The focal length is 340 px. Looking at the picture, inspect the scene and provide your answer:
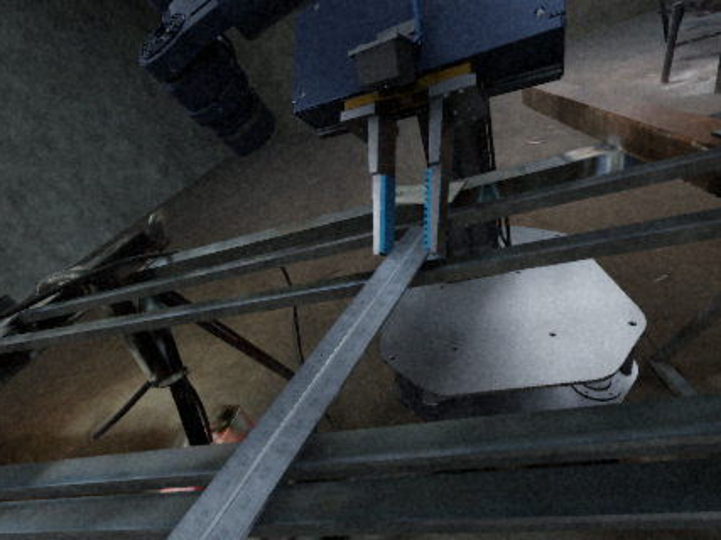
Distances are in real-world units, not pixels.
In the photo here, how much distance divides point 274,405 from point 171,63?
1.123 ft

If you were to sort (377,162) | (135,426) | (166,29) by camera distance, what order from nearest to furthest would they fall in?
1. (377,162)
2. (166,29)
3. (135,426)

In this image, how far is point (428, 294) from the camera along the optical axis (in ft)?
3.073

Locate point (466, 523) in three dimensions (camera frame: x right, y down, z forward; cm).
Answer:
(3.1, 7.4, 10.1)

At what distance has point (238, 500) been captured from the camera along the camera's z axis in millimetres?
112

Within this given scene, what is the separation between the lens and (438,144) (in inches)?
7.44

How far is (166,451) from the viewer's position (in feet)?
0.488

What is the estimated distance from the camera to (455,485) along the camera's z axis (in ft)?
0.352

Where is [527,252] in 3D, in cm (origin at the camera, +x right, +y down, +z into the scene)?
(9.2, -1.0, 19.3)

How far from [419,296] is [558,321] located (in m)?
0.329

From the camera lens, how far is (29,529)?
0.443 ft

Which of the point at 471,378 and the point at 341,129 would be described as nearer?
the point at 341,129

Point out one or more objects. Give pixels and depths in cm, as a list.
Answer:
- combination square (306, 399): 13.9 cm

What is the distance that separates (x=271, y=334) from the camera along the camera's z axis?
167.6 centimetres

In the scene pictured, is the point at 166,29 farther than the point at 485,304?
No

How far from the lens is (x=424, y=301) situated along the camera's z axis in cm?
91.8

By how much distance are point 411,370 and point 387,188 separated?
0.600 m

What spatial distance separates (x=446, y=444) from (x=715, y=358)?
130.2 cm
